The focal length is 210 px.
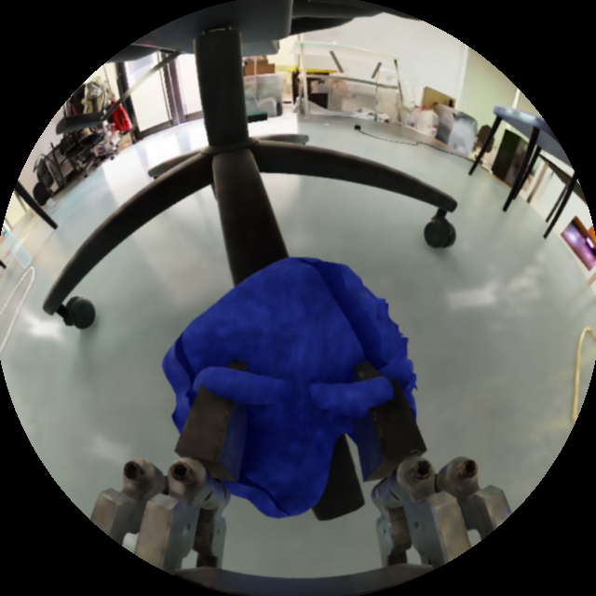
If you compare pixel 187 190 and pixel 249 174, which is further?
pixel 187 190

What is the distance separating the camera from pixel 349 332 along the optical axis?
0.246 ft

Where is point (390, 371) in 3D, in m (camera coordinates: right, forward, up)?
(0.032, 0.065, -0.026)

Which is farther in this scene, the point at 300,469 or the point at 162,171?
the point at 162,171

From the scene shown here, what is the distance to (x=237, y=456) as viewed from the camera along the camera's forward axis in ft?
0.160

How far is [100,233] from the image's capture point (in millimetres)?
157

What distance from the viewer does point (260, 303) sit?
0.084 m

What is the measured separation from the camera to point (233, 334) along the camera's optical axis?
75mm

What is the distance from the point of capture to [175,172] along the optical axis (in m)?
0.179

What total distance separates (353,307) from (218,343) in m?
0.057

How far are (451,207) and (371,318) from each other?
0.316 meters

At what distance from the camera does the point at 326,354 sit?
0.235 ft

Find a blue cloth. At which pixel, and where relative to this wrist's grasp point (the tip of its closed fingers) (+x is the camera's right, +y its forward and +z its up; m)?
(290,339), offset (-0.004, -0.020, 0.006)

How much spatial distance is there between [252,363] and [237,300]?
3.2cm

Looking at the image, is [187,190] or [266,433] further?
[187,190]

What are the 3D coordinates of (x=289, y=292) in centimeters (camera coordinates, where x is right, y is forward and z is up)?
(-0.3, 8.2, 0.2)

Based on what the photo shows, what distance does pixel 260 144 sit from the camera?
19.9cm

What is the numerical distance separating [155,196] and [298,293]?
0.709 feet

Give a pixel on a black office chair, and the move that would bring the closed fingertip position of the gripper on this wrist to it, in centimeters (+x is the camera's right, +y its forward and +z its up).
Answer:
[261, 244], offset (-2.4, 3.2, 5.4)
